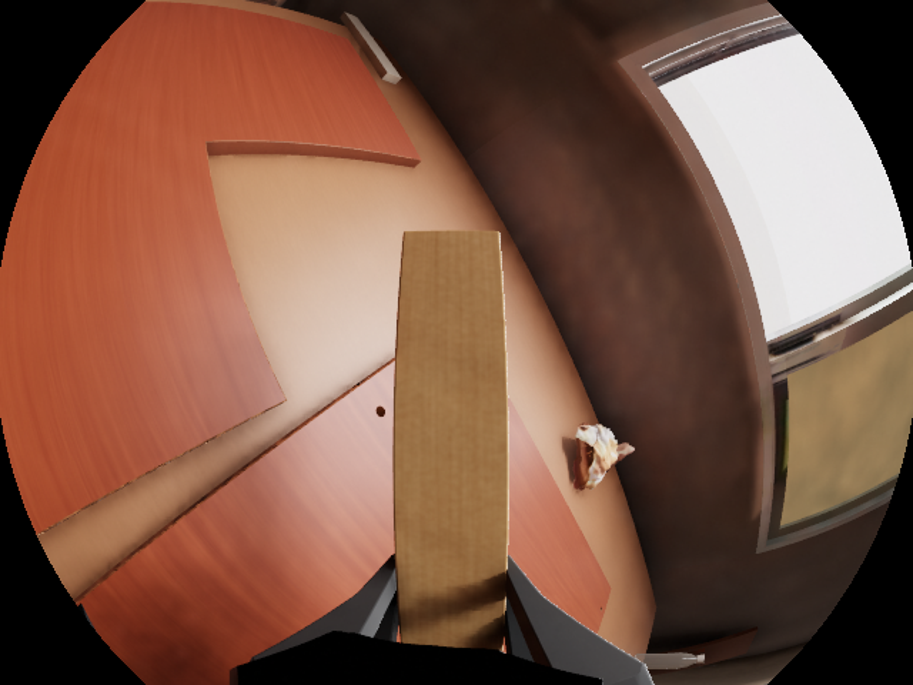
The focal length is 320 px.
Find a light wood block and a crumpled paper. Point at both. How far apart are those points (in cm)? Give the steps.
Light wood block: at (438, 337), depth ≈ 10.9 cm
Crumpled paper: at (591, 467), depth ≈ 41.4 cm
Offset across the image ≈ 27.5 cm
Depth offset = 41.4 - 10.9 = 30.5 cm
Straight-line distance = sqrt(offset across the image^2 + depth offset^2) = sqrt(27.5^2 + 30.5^2) = 41.1 cm
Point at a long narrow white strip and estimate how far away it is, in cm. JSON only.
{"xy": [348, 20], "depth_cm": 39.7}
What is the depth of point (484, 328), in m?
0.11
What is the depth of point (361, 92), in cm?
33.0
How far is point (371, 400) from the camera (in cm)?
21.4
